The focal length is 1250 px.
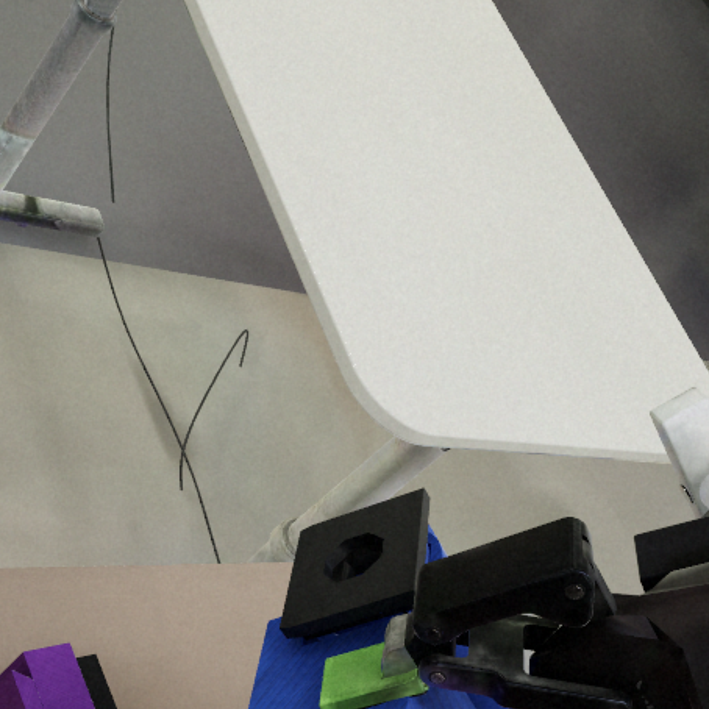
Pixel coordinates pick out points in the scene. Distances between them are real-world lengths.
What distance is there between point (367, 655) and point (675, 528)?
4.57 inches

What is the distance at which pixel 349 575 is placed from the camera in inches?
18.83

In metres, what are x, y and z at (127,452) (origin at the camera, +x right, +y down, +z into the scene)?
(-0.379, 0.163, 2.071)

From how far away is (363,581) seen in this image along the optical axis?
45.7 cm

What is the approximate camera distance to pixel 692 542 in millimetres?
432

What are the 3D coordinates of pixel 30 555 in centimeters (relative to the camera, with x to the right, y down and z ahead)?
(-48.0, 29.7, 182.3)

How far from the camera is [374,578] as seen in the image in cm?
45.5

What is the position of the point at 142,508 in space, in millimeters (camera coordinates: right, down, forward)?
(-344, 250, 2017)

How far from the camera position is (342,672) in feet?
1.41

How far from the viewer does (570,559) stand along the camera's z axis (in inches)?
15.07

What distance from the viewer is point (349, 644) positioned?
452 millimetres

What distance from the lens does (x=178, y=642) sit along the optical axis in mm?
739

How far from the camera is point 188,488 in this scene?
210.9cm

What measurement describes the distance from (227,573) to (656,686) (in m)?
0.44

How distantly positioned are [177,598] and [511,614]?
40.6cm

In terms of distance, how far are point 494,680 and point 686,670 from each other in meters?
0.06
